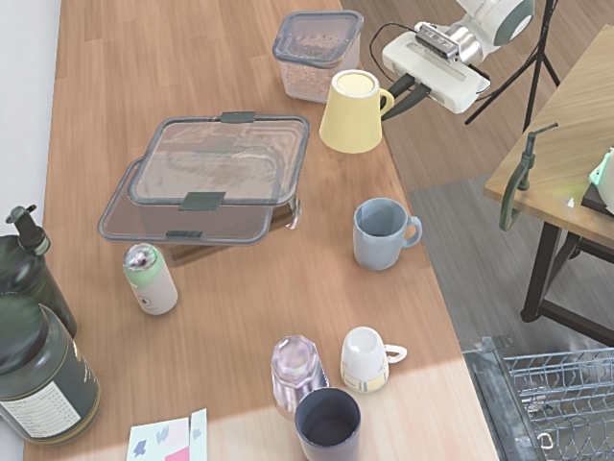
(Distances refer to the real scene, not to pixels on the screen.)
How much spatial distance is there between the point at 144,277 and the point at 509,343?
59.3 cm

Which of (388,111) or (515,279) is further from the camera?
(515,279)

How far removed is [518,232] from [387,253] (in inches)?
52.60

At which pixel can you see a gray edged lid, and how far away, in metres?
(198, 152), 1.332 metres

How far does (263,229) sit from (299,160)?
14.9cm

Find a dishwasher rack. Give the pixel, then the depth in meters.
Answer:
(549, 404), 1.414 meters

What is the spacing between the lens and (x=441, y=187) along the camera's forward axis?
2.55 metres

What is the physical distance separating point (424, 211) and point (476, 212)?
6.73 inches

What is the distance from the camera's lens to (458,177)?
8.444 feet

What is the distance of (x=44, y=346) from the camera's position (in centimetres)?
94.9

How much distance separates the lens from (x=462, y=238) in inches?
94.54

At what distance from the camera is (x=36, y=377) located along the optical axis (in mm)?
943

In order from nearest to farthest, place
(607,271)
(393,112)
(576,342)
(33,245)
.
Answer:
(33,245), (393,112), (576,342), (607,271)

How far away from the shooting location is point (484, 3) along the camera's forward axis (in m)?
1.25

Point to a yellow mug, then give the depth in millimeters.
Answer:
[363,90], 1212 millimeters

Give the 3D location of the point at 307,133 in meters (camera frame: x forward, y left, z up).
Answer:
(1.330, -0.001, 0.174)

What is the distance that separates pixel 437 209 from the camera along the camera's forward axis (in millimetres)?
2488

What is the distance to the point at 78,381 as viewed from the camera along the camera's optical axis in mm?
1024

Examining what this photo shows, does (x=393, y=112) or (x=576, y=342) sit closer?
(x=393, y=112)

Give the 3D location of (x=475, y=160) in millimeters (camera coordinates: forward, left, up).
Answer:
(2615, -596, 246)
